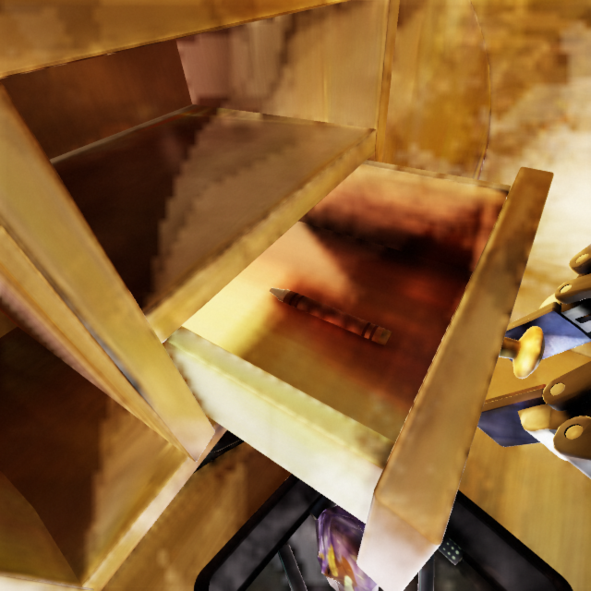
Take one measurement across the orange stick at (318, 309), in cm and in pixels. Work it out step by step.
Physical span ≈ 8.8 cm
Edge pixels: (269, 290), (390, 339)
Span in the image = √((390 - 269)² + (339 - 290)²) = 131 px
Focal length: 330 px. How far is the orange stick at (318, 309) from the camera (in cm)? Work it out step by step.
Depth = focal length × physical span / span in the image = 330 × 8.8 / 131 = 22.2 cm
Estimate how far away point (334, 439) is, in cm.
10.1
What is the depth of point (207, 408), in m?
0.169
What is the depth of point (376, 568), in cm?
11.9
